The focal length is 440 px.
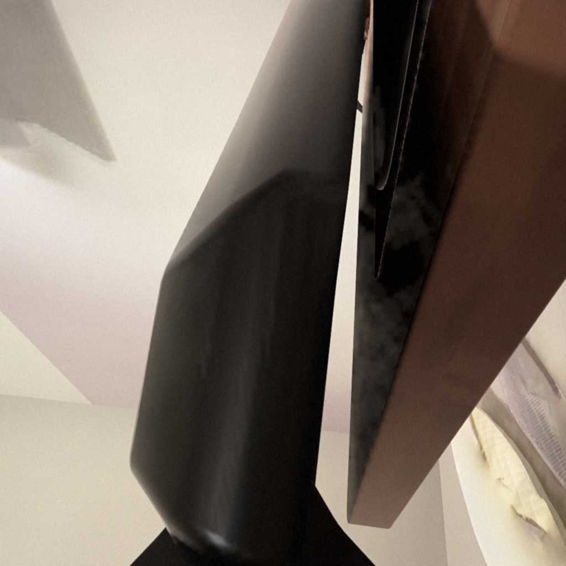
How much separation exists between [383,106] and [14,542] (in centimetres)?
197.8

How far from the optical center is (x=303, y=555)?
6.2 cm

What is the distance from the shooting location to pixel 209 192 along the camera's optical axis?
0.035 meters

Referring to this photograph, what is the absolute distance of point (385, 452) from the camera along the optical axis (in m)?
0.116

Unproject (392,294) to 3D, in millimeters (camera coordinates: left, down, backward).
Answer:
(-24, 2, -96)

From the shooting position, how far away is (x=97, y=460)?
1.714 m

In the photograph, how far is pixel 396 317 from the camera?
8.7 centimetres

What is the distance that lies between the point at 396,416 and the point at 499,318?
0.133 feet

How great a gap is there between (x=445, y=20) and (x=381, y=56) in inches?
3.78

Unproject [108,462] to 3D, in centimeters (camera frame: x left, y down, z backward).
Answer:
(67.8, 69.7, -170.7)

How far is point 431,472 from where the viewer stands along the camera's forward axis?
1.627 meters

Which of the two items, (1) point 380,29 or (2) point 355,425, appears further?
(2) point 355,425

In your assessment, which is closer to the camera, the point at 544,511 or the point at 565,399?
the point at 544,511

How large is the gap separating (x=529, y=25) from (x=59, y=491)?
1996 millimetres

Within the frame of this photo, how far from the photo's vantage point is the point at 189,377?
0.024 meters

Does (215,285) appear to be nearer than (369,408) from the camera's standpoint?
Yes

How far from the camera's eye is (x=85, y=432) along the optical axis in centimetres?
178.6
